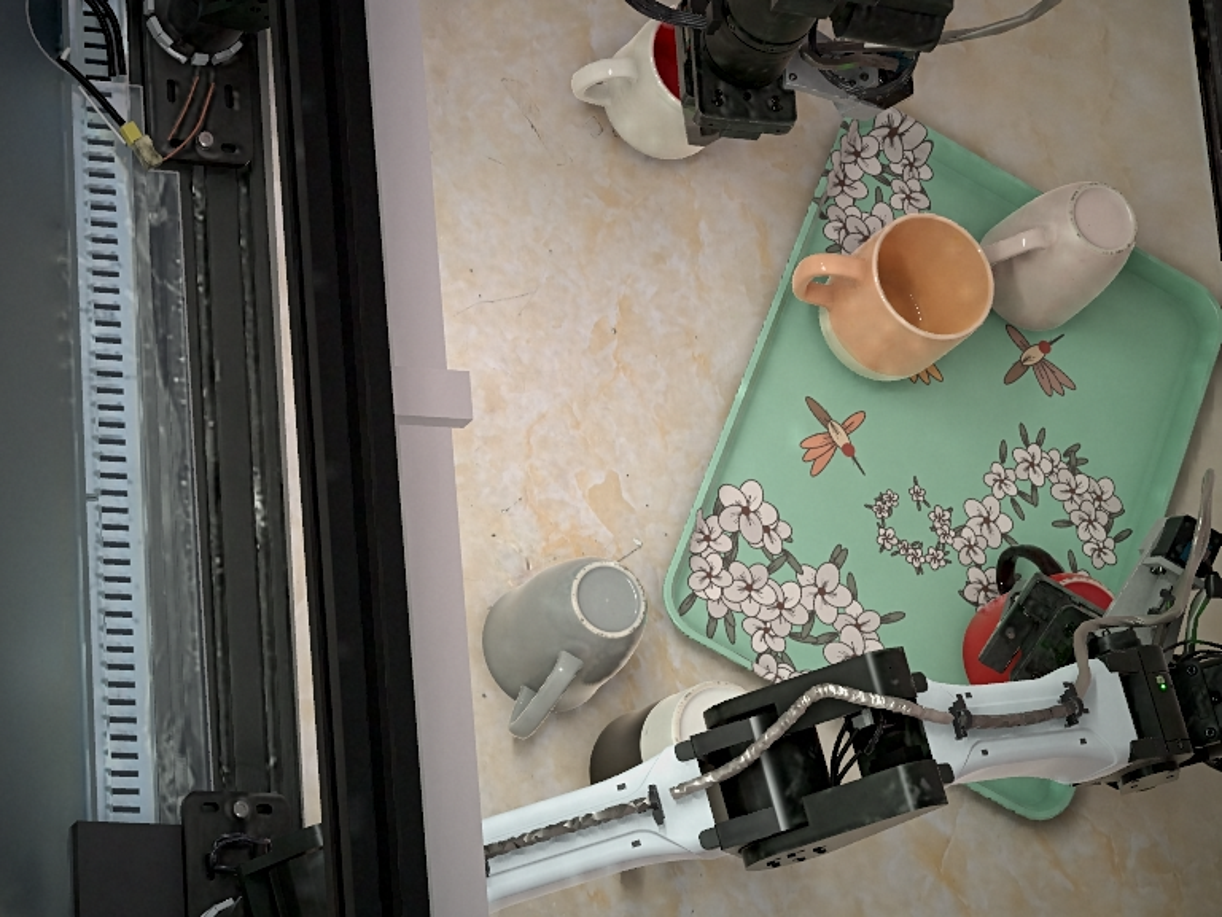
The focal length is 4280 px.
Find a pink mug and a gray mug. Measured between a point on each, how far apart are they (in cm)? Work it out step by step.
Pink mug: at (1047, 253), depth ≈ 283.7 cm
Gray mug: at (524, 642), depth ≈ 261.9 cm
Gap in the image plane ≈ 42.3 cm
Depth gap = 283.7 - 261.9 = 21.8 cm
Total distance = √(gap in the image plane² + depth gap²) = √(42.3² + 21.8²) = 47.6 cm
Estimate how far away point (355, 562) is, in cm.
160.4
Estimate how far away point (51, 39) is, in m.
2.701
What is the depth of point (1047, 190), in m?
2.957
